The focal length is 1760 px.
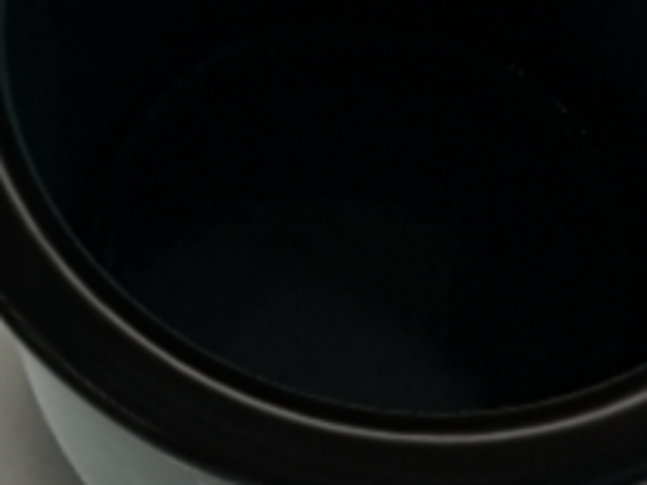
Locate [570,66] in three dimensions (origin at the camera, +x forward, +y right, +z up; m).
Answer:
(0.251, 0.035, 0.025)

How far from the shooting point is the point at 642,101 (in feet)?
0.780

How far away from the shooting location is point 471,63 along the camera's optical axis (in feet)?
0.853

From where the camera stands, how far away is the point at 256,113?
255 millimetres

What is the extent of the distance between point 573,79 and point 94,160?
69 mm

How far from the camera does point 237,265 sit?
24.7cm

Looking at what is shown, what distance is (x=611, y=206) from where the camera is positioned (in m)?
0.253

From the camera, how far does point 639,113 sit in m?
0.240

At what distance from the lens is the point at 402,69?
25.9cm

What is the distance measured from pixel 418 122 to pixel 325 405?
0.338ft

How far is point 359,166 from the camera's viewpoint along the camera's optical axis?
25.3 cm

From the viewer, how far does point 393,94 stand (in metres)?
0.258

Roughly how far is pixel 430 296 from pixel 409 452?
9.0 centimetres

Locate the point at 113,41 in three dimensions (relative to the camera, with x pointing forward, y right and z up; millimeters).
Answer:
(231, -27, 26)

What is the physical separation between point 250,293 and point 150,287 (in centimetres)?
1.4

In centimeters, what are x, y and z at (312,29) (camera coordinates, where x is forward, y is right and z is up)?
(26.0, -0.2, 3.1)

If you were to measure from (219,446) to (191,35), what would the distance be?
106 millimetres
